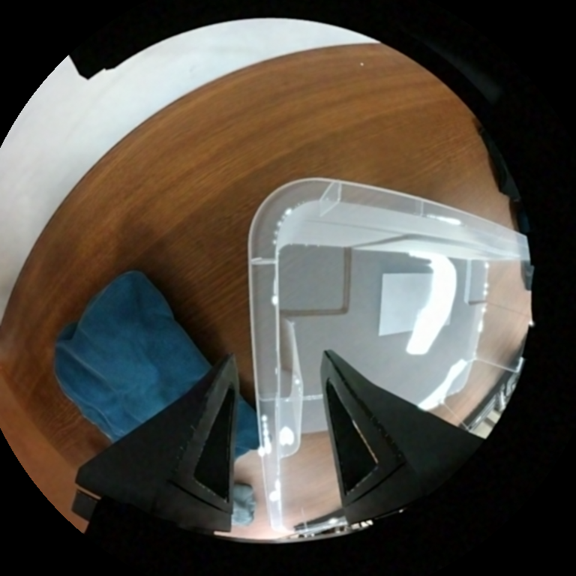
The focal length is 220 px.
[request] How much should the hand move in the plane at right angles to the fingers to point right at the spot at pixel 197,115? No need to be exact.
[reply] left: 0.08m / up: 0.17m
[request] How far are the gripper fingertips from the spot at pixel 143,280? No need to be exact.
[reply] ~0.15m
[request] Which way is the spot at pixel 205,228 from the hand, and how far along each of the hand's axes? No need to be exact.
[reply] left: 0.07m / up: 0.04m / forward: 0.14m
[request] By how much should the gripper move forward to bring its tips level with the spot at pixel 197,115? No need to be exact.
[reply] ~0.17m
